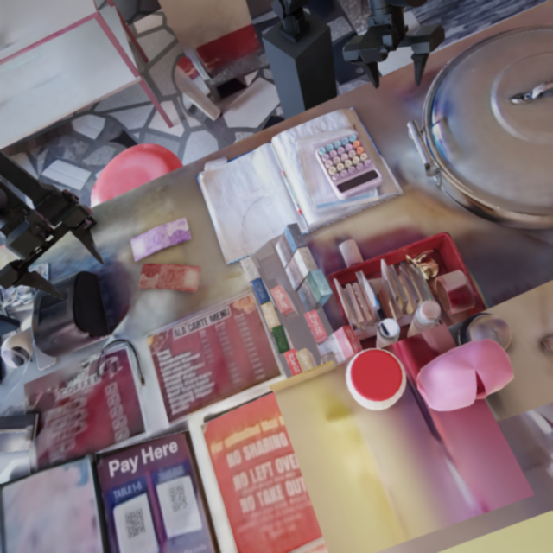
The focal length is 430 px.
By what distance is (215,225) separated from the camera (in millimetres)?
1069

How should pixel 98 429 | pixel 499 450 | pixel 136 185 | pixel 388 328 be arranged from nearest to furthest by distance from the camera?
pixel 499 450 → pixel 388 328 → pixel 98 429 → pixel 136 185

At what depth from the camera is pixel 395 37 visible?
757mm

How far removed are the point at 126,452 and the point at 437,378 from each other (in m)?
0.713

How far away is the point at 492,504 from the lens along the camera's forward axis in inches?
22.74

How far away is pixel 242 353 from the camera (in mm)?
959

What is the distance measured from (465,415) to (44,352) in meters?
0.869

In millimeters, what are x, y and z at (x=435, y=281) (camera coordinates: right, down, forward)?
(327, 10, 894)

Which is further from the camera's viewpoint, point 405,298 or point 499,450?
point 405,298

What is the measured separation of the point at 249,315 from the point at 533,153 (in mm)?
665

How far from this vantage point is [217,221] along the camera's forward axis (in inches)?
41.95

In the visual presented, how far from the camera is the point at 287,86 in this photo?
1.369 meters

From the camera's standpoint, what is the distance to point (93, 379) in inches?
39.85

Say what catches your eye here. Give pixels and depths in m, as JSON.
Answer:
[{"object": "red banknote", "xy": [186, 279], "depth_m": 1.044}, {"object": "maroon menu card", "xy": [66, 427], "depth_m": 0.989}, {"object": "open notebook", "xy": [274, 214], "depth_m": 1.042}, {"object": "large silver pot", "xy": [429, 170], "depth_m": 0.914}, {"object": "plum payment sign", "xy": [136, 509], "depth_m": 0.896}]

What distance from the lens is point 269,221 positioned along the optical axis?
1.040 meters

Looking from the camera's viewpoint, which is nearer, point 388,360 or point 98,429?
point 388,360

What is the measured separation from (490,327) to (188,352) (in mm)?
625

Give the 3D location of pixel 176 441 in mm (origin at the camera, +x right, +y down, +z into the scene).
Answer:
(-213, 351, 924)
